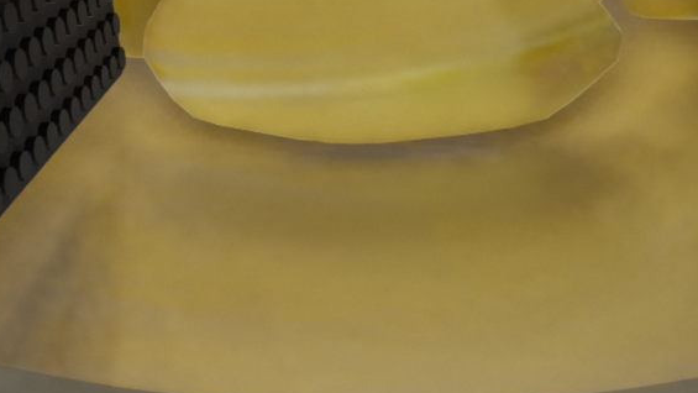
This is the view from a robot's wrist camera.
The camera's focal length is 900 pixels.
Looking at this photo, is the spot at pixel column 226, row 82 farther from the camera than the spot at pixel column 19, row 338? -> Yes.
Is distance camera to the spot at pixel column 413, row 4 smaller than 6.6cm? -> No.
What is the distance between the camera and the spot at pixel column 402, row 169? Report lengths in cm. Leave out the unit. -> 14.1
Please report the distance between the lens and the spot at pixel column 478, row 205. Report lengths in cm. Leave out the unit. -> 13.1
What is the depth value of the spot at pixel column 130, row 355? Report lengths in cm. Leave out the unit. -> 11.0
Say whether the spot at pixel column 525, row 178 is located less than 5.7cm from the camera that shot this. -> No.
